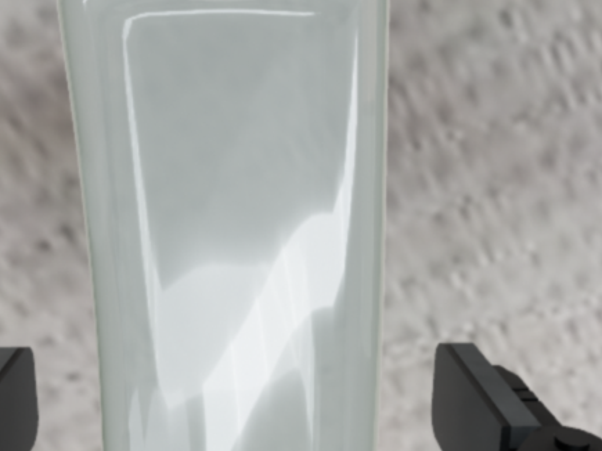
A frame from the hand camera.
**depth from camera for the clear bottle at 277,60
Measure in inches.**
4.3in

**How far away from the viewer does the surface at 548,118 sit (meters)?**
0.177m

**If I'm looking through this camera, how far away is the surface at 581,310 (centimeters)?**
19.0cm

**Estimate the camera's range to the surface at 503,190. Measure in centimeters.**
18.0cm

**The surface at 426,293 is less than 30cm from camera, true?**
yes

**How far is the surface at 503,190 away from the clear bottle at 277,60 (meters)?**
0.093m

